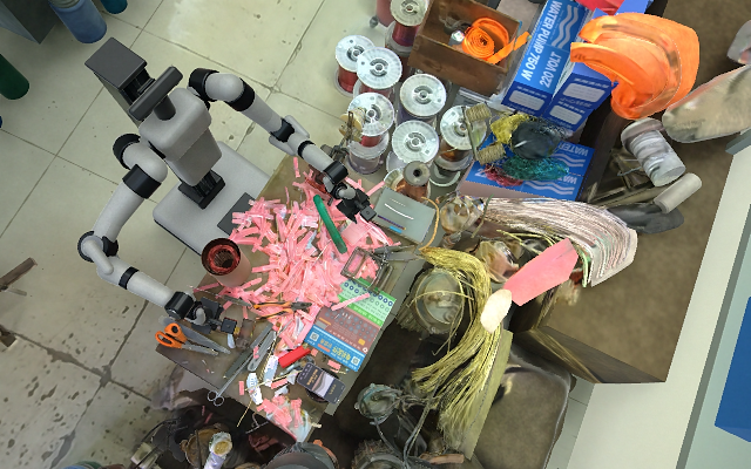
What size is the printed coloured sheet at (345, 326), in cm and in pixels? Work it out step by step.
True size ≈ 26.2 cm
Edges: (330, 356), (366, 289)
Apparent size = √((366 − 330)² + (356 − 289)²) = 76 px
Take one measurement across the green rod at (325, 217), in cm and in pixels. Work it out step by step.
True size ≈ 24.0 cm
Edges: (314, 196), (344, 253)
Apparent size = √((344 − 314)² + (253 − 196)²) = 64 px
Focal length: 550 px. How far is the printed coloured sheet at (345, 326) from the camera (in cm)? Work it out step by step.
Depth = focal length × true size / apparent size = 550 × 26.2 / 76 = 189.6 cm
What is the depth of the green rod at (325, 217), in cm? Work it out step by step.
Depth = focal length × true size / apparent size = 550 × 24.0 / 64 = 206.2 cm
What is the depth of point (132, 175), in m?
1.526
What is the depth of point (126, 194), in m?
1.526
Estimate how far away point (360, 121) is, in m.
1.922
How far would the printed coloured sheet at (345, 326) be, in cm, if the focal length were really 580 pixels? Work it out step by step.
Depth = focal length × true size / apparent size = 580 × 26.2 / 76 = 199.9 cm
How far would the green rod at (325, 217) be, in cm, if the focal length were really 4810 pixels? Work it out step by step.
Depth = focal length × true size / apparent size = 4810 × 24.0 / 64 = 1803.8 cm
